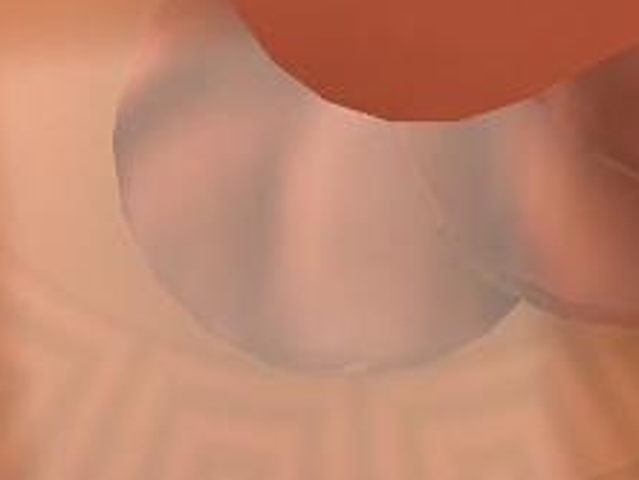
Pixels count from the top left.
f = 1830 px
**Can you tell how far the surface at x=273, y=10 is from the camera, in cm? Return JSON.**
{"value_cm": 9.6}

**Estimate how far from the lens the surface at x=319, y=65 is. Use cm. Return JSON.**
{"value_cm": 9.6}

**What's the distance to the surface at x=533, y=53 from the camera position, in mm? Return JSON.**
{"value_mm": 96}

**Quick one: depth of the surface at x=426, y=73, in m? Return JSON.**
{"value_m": 0.096}

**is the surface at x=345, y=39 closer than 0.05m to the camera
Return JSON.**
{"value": false}

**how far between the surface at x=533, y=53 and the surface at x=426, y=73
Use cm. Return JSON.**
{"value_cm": 0.6}

